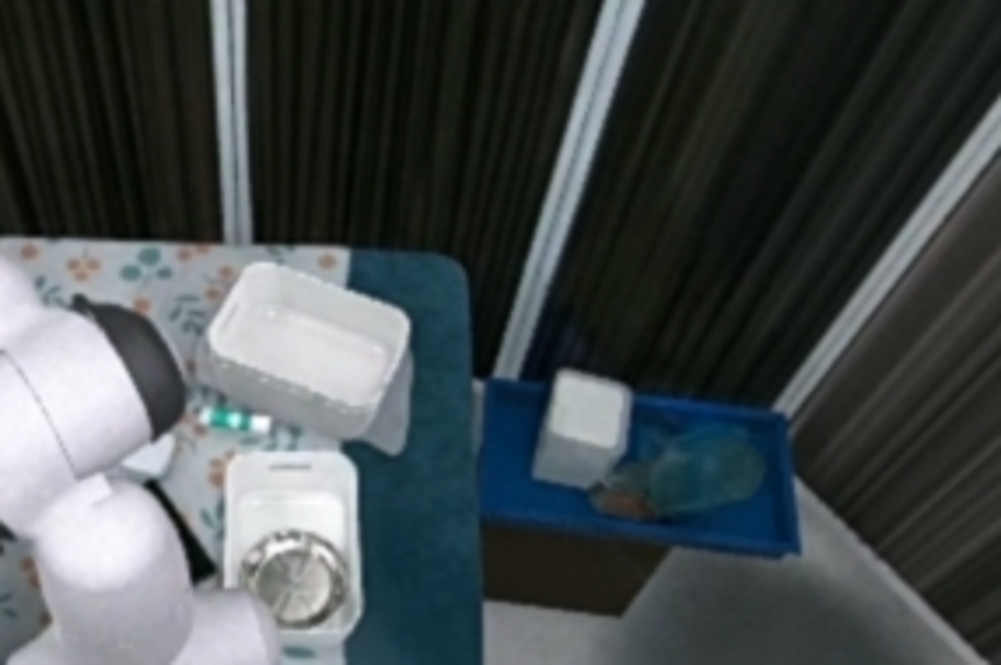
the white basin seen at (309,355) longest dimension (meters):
0.26
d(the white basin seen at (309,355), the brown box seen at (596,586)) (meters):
0.82
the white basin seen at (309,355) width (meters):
0.15
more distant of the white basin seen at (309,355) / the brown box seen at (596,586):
brown box
